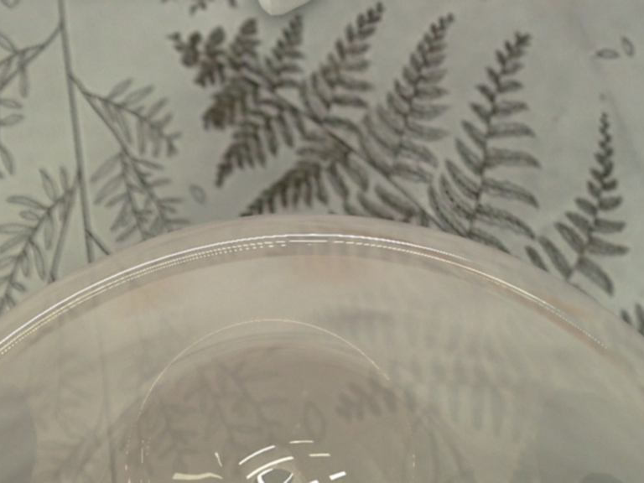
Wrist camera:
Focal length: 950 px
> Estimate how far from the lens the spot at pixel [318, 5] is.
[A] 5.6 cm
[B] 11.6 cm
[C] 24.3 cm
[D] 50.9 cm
C
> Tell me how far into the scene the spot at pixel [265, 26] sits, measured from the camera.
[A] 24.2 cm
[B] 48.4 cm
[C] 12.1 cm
A
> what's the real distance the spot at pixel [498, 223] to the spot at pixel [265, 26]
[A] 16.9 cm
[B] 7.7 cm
B
